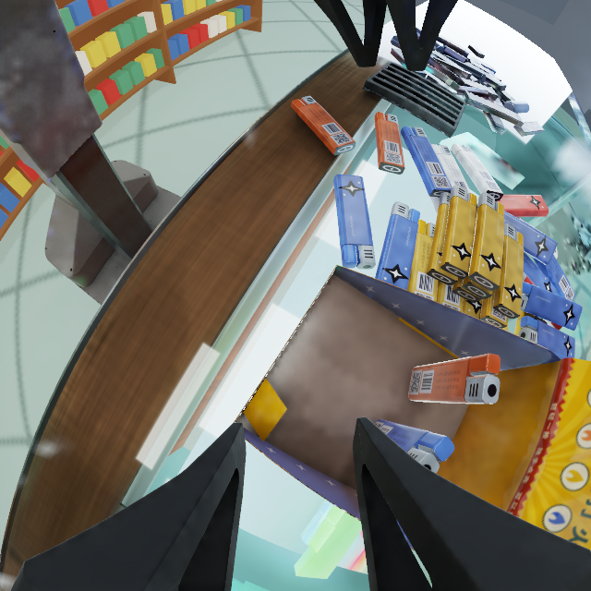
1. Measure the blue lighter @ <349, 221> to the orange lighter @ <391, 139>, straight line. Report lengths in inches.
4.5 in
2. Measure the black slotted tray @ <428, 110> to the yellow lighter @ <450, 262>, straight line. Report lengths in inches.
8.7 in
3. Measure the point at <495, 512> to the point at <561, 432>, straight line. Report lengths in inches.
5.1 in
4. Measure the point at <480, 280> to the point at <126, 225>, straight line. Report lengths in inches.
33.7 in
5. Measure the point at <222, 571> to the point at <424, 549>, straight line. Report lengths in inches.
2.2 in
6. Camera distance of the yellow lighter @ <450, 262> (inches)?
7.4 in
